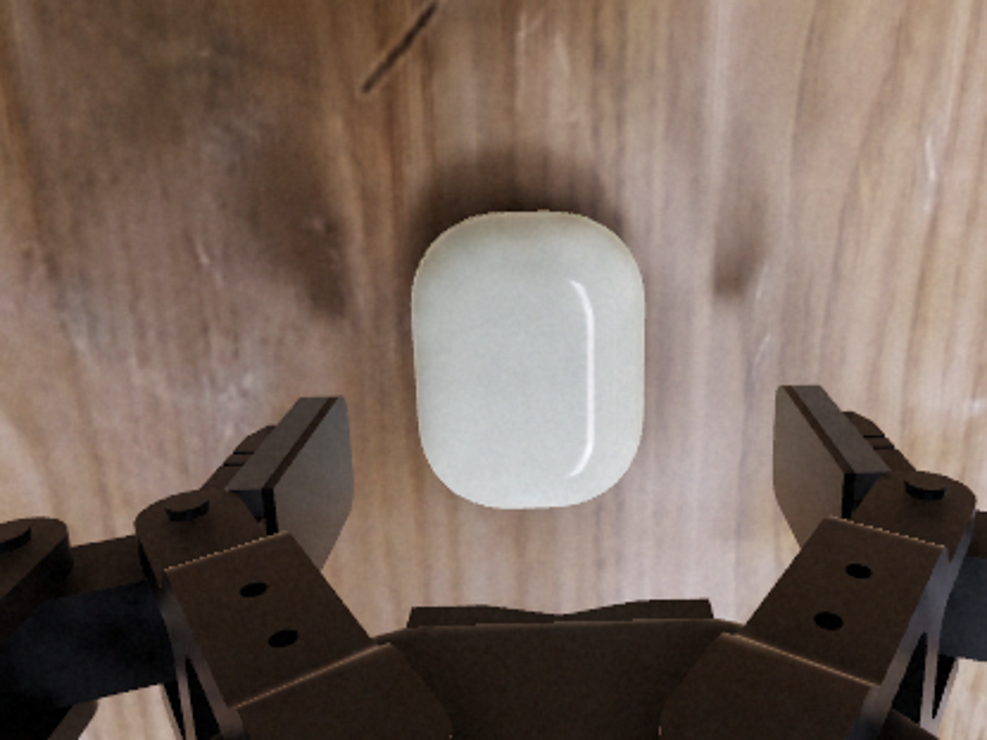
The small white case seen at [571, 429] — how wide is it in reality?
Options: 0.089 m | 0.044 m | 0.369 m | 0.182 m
0.044 m
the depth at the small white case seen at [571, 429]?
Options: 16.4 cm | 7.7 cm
16.4 cm
